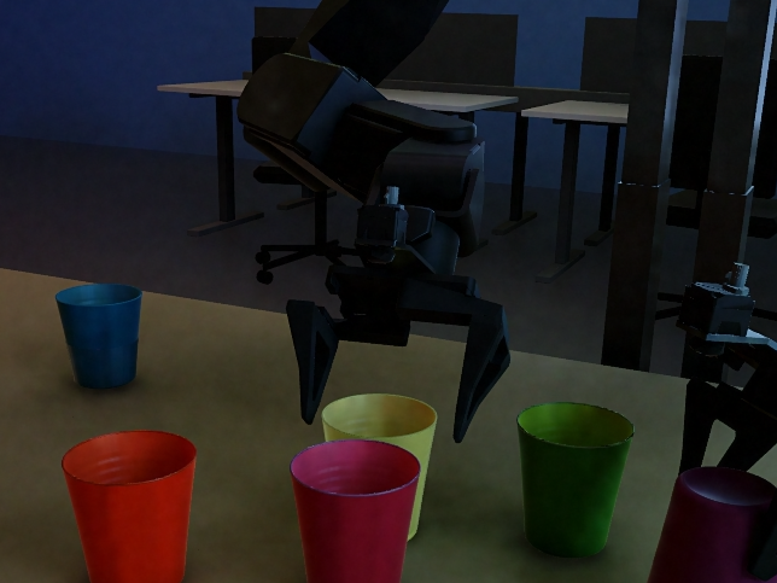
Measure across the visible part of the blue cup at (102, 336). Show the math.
True span ≈ 6.4 cm
Opposite edges: (65, 336), (138, 336)
Apparent span = 138 - 65 = 73 px
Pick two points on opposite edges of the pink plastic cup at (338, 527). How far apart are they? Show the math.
True span ≈ 6.4 cm
Opposite edges: (299, 527), (410, 527)
Apparent span = 410 - 299 = 111 px
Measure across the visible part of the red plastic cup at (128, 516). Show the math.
True span ≈ 6.4 cm
Opposite edges: (78, 529), (190, 502)
Apparent span = sqrt((190 - 78)^2 + (529 - 502)^2) = 115 px
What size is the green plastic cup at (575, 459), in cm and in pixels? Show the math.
True span ≈ 10.6 cm
Opposite edges: (575, 403), (575, 558)
Apparent span = 558 - 403 = 155 px
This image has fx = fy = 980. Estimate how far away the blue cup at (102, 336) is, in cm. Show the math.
Depth = focal length * true span / apparent span = 980 * 6.4 / 73 = 85.9 cm
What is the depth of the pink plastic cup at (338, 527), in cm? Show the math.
Depth = focal length * true span / apparent span = 980 * 6.4 / 111 = 56.5 cm
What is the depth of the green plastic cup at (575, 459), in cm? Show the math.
Depth = focal length * true span / apparent span = 980 * 10.6 / 155 = 67.0 cm
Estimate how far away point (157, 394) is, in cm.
90.1
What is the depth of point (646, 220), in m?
1.103
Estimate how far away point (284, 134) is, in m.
0.844
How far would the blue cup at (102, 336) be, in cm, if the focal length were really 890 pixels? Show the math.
Depth = focal length * true span / apparent span = 890 * 6.4 / 73 = 78.0 cm
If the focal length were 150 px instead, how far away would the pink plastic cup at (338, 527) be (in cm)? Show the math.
Depth = focal length * true span / apparent span = 150 * 6.4 / 111 = 8.6 cm
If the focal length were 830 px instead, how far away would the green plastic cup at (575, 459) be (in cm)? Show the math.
Depth = focal length * true span / apparent span = 830 * 10.6 / 155 = 56.8 cm
